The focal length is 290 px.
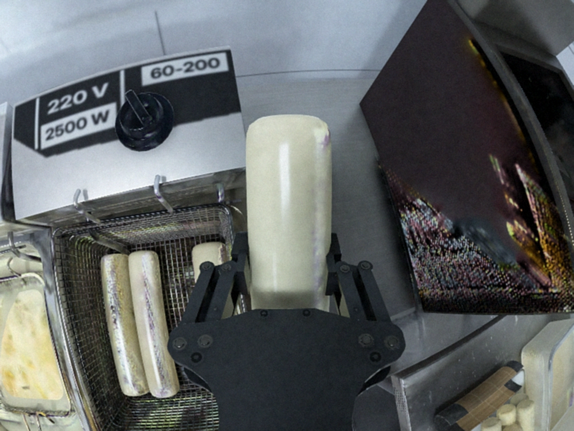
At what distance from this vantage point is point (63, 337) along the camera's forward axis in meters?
0.248

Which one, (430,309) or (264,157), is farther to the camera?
(430,309)

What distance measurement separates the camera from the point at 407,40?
37.1cm

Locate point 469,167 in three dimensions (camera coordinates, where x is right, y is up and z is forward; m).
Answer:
(0.242, 0.064, 0.327)

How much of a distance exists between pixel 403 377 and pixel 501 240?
12.49 inches

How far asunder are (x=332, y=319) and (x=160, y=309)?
11.26 inches

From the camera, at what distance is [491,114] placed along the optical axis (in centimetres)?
27.0

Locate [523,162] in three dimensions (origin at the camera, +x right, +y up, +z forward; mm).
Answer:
(262, 58, 242)

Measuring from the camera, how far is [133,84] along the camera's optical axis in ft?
0.738

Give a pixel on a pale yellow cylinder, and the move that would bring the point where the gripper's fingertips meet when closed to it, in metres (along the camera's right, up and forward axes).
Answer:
[297, 204], offset (0.005, 0.019, -0.034)

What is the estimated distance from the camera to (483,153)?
0.299 meters

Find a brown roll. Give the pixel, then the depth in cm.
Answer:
(499, 385), 41.3 cm

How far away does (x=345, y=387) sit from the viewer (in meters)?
0.083

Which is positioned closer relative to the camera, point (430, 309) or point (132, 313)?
point (132, 313)

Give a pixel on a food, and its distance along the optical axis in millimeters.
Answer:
[30,366], 256 millimeters

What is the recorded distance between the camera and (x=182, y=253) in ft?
1.225

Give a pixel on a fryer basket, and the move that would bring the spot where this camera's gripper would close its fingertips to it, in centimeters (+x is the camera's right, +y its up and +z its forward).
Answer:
(102,221), offset (-17.8, 0.8, 7.9)

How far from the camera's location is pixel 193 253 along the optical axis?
0.341 metres

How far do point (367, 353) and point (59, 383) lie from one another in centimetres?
42.3

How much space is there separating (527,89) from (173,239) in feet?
2.308

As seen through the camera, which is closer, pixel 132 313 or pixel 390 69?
pixel 132 313
